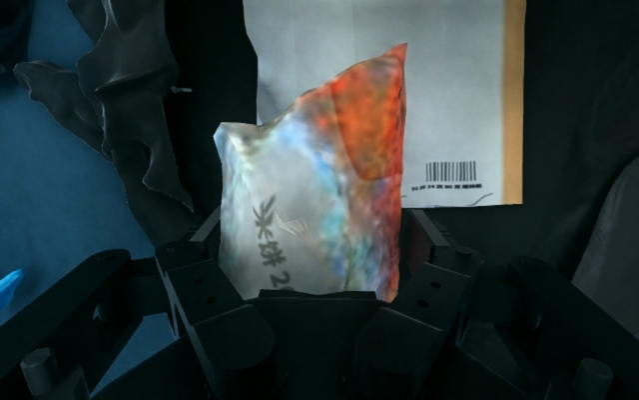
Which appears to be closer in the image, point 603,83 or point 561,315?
point 561,315

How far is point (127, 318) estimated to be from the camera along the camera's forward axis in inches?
4.01

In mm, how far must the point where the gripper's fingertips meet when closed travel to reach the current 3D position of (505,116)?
116

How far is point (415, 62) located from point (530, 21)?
0.213 feet

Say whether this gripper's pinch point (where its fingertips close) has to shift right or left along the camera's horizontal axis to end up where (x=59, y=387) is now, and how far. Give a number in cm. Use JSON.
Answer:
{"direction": "left", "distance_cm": 5.3}

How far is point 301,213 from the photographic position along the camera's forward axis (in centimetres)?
10.6

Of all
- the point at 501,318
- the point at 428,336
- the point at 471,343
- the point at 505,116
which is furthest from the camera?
the point at 471,343

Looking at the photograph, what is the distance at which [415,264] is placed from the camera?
0.129m

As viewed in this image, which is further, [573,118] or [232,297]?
[573,118]

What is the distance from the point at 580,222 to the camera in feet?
0.587

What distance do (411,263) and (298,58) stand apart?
5.17 inches

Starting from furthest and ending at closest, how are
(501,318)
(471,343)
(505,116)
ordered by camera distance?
(471,343) > (505,116) > (501,318)

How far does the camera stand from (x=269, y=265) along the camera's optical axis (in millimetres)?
108

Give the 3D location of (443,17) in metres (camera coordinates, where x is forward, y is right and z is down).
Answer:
(0.175, 0.066, -0.097)

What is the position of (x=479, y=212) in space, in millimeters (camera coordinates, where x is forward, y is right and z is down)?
(189, 92, 7)

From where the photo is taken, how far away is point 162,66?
19.0 centimetres

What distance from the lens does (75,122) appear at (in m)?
0.222

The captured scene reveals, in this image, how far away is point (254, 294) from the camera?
0.114 metres

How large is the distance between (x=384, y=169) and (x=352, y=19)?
0.108 metres

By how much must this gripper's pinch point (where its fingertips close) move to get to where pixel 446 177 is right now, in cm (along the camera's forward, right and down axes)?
(3.3, 7.2, -2.4)

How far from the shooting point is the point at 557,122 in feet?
0.589

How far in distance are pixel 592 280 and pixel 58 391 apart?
208 mm

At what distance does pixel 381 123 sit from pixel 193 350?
8.8cm

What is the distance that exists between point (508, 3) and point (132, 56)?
0.207 meters

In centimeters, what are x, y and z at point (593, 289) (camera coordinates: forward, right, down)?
(16.0, 13.3, 4.3)

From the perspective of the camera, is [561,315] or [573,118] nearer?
[561,315]

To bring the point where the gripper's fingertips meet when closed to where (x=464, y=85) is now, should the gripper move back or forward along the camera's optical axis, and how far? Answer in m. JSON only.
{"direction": "forward", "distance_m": 0.024}
